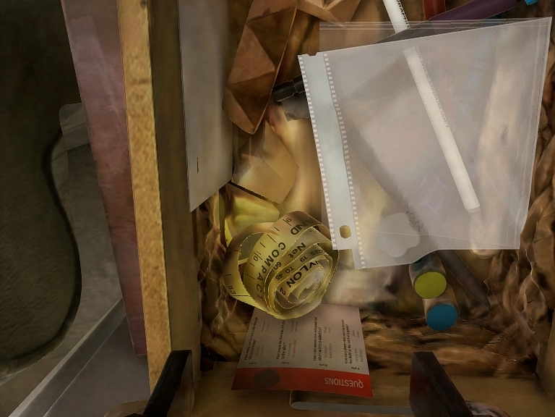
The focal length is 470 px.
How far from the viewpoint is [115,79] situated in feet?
0.947

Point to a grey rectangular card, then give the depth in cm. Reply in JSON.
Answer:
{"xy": [207, 96], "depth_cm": 23.0}

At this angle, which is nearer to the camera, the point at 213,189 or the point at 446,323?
the point at 213,189

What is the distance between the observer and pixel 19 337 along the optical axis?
0.918ft

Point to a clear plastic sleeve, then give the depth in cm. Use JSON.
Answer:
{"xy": [414, 119], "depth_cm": 24.7}

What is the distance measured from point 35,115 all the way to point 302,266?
9.21 inches

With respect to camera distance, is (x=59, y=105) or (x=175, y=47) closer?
(x=175, y=47)

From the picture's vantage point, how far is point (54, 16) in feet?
1.380

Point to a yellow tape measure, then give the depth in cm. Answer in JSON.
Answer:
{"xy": [280, 272], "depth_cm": 26.0}

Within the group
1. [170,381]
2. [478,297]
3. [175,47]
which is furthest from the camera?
[478,297]

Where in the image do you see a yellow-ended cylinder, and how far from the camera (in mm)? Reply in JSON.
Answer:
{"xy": [427, 287], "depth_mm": 273}

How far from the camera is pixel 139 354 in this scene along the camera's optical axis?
33.9cm

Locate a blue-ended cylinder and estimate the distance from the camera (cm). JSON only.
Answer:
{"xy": [440, 305], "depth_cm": 27.1}

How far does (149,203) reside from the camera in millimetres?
180

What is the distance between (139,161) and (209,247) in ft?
0.312

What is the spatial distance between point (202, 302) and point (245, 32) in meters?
0.144

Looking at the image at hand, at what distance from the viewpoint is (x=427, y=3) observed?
24.3 centimetres

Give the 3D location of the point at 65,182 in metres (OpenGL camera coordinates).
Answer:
(-0.175, 0.022, -0.391)

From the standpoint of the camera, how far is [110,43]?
0.930ft

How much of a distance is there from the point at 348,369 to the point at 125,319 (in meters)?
0.206

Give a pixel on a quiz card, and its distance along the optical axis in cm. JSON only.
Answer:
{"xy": [272, 359], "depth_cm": 24.4}

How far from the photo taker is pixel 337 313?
0.954ft

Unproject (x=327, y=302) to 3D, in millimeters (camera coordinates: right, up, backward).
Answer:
(32, -60, -302)
